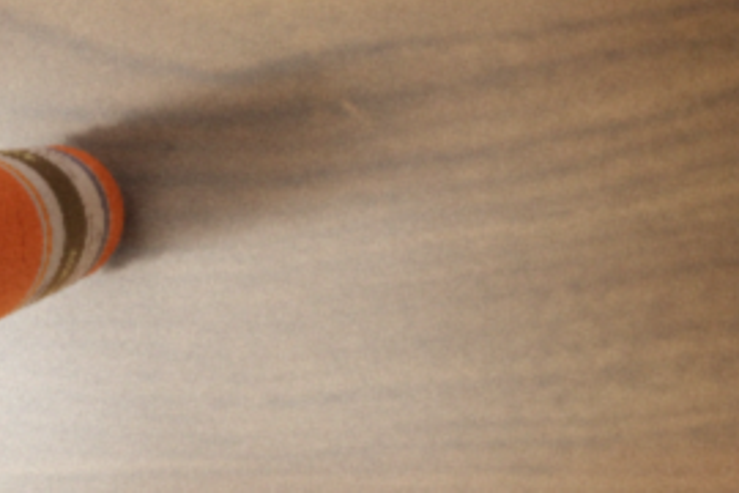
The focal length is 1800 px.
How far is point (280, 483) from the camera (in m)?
0.330
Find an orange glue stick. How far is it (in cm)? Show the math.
Position in the image: (83, 204)
Edge pixels: (21, 148), (62, 289)
Size in pixels = √((62 − 21)² + (289 − 148)²) = 147 px
True size ≈ 2.4 cm
Depth = focal length × true size / size in pixels = 1800 × 2.4 / 147 = 29.4 cm
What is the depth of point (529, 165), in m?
0.331
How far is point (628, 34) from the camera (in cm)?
33.2
